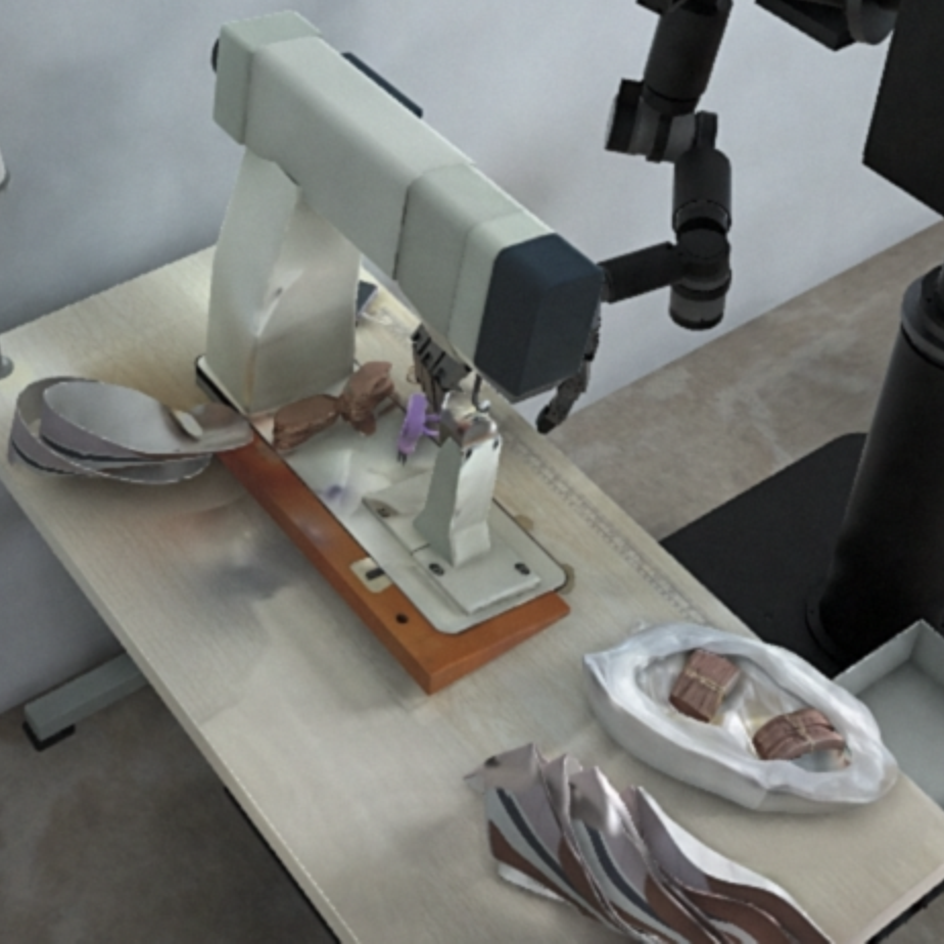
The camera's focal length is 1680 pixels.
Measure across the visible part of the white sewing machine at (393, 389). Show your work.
True size ~ 52.1 cm
Endpoints: (379, 592), (415, 104)
Size in pixels = sqrt((415 - 379)**2 + (592 - 104)**2) = 489 px
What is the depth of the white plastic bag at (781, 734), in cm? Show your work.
True size ~ 32.2 cm
Endpoints: (584, 654), (894, 780)
Size in pixels = sqrt((894 - 584)**2 + (780 - 654)**2) = 335 px
Distance = focal length * true size / size in pixels = 1680 * 32.2 / 335 = 161.5 cm
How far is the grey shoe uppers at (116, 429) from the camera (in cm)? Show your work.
True size ~ 22.3 cm
Endpoints: (40, 417), (231, 449)
Size in pixels = sqrt((231 - 40)**2 + (449 - 417)**2) = 194 px
Distance = focal length * true size / size in pixels = 1680 * 22.3 / 194 = 193.1 cm
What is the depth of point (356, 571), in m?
1.81
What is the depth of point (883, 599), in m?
2.15
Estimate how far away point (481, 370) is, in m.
1.64
